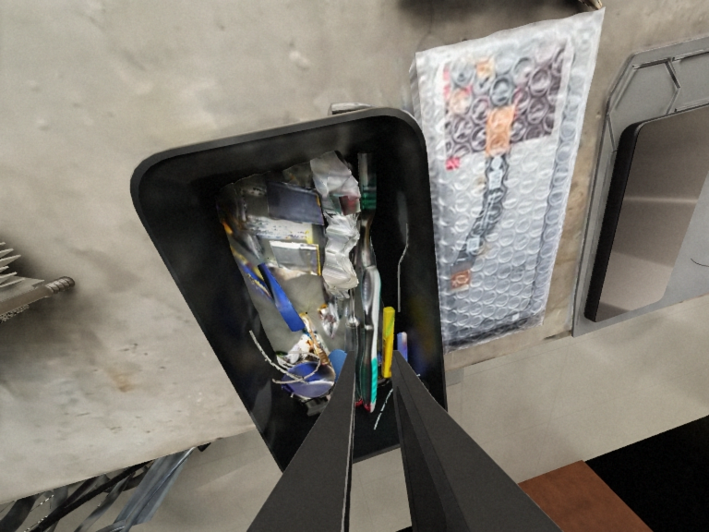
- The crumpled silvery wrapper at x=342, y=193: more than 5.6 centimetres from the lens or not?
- Yes.
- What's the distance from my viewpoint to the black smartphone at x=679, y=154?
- 15.3 centimetres.
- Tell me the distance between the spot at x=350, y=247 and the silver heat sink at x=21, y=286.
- 16.1 centimetres.
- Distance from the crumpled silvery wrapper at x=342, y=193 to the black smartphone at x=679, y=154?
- 24.2 centimetres.
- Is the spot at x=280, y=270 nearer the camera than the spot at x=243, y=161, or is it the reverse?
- The spot at x=243, y=161.
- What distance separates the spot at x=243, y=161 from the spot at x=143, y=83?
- 6.6 centimetres.
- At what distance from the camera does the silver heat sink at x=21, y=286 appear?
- 10.6 centimetres.
